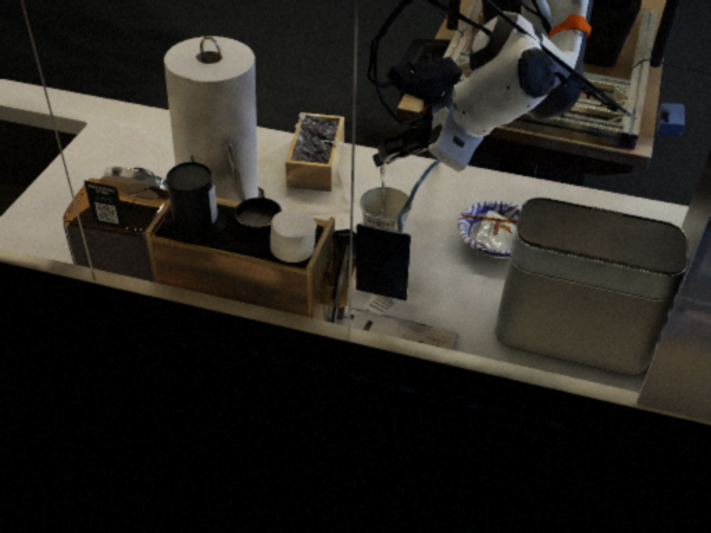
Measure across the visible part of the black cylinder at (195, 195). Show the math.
Actual span ≈ 11.6 cm
Edge pixels: (195, 162), (195, 242)
Span in pixels = 242 - 162 = 80 px
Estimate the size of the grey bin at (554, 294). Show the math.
Actual span ≈ 23.6 cm
Edge pixels: (508, 266), (672, 304)
Span in pixels = sqrt((672 - 508)^2 + (304 - 266)^2) = 168 px
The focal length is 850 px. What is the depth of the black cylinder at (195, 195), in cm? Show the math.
Distance = focal length * actual span / span in pixels = 850 * 11.6 / 80 = 123.2 cm
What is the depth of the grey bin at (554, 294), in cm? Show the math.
Distance = focal length * actual span / span in pixels = 850 * 23.6 / 168 = 119.4 cm
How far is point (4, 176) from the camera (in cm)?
198.0
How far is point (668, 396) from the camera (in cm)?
111.3
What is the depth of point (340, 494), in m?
1.372
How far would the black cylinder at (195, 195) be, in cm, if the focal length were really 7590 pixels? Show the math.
Distance = focal length * actual span / span in pixels = 7590 * 11.6 / 80 = 1100.5 cm
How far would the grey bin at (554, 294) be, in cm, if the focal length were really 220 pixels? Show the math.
Distance = focal length * actual span / span in pixels = 220 * 23.6 / 168 = 30.9 cm
